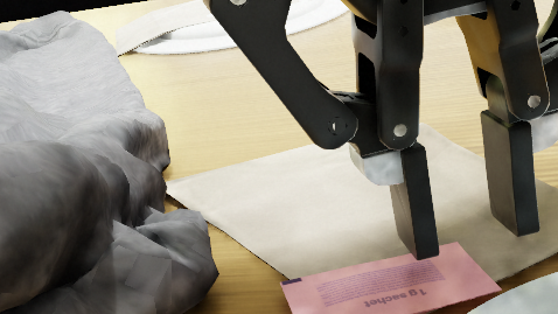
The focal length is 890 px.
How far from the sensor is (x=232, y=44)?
0.630 meters

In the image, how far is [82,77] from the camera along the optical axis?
23.34 inches

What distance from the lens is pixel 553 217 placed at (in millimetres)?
313

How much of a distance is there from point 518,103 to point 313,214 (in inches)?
4.24

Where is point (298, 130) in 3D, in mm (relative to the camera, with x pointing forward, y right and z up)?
(447, 9, 13)

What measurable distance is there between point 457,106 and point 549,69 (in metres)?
0.171

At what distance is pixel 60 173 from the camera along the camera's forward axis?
0.254 meters

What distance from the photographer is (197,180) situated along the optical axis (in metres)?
0.396

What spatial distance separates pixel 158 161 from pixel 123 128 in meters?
0.053

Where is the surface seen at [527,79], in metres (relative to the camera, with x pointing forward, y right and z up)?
(0.264, 0.072, 0.022)

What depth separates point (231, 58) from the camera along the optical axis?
60.5cm

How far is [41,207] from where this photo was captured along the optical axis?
244 millimetres

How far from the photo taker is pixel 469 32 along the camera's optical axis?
27.8 centimetres
